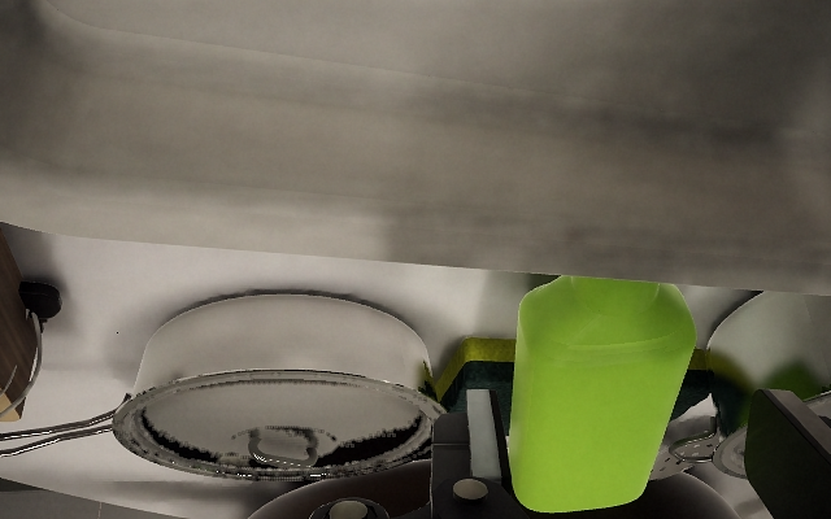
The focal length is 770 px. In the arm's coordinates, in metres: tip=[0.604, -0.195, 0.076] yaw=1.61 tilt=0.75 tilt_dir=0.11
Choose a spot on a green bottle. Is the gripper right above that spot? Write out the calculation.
Green bottle: pixel (583, 437)
Spot straight below the gripper: (597, 327)
Gap right in the image ≈ 0.001 m
Gap up in the image ≈ -0.040 m
Image right, in the arm's axes = (cos(yaw), sin(yaw)) = (cos(1.61), sin(1.61)) = (-0.039, 0.999)
Image up, in the arm's axes = (-sin(yaw), cos(yaw)) = (-0.999, -0.039)
Move = gap right · image right + gap up · image up = 0.001 · (-0.039, 0.999) + (-0.040) · (-0.999, -0.039) = (0.040, 0.003) m
Target = tip + move = (0.604, -0.195) + (0.040, 0.003) = (0.644, -0.192) m
Length of the move = √(0.040² + 0.003²) = 0.040 m
Lined up (within 0.02 m)? 0.040 ≥ 0.02, so no
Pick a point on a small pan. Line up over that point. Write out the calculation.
Small pan: pixel (361, 336)
Spot straight below the gripper: (597, 327)
Gap right in the image ≈ -0.057 m
Gap up in the image ≈ -0.024 m
Image right, in the arm's axes = (cos(yaw), sin(yaw)) = (cos(1.61), sin(1.61)) = (-0.039, 0.999)
Image up, in the arm's axes = (-sin(yaw), cos(yaw)) = (-0.999, -0.039)
Move = gap right · image right + gap up · image up = -0.057 · (-0.039, 0.999) + (-0.024) · (-0.999, -0.039) = (0.026, -0.056) m
Target = tip + move = (0.604, -0.195) + (0.026, -0.056) = (0.630, -0.251) m
Length of the move = √(0.026² + (-0.056)²) = 0.062 m
Already lined up (within 0.02 m)? 0.062 ≥ 0.02, so no
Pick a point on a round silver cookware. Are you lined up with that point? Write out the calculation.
Round silver cookware: pixel (238, 424)
Spot straight below the gripper: (597, 327)
Gap right in the image ≈ -0.094 m
Gap up in the image ≈ -0.042 m
Image right, in the arm's axes = (cos(yaw), sin(yaw)) = (cos(1.61), sin(1.61)) = (-0.039, 0.999)
Image up, in the arm's axes = (-sin(yaw), cos(yaw)) = (-0.999, -0.039)
Move = gap right · image right + gap up · image up = -0.094 · (-0.039, 0.999) + (-0.042) · (-0.999, -0.039) = (0.046, -0.092) m
Target = tip + move = (0.604, -0.195) + (0.046, -0.092) = (0.650, -0.287) m
Length of the move = √(0.046² + (-0.092)²) = 0.103 m
Lined up (within 0.02 m)? 0.103 ≥ 0.02, so no
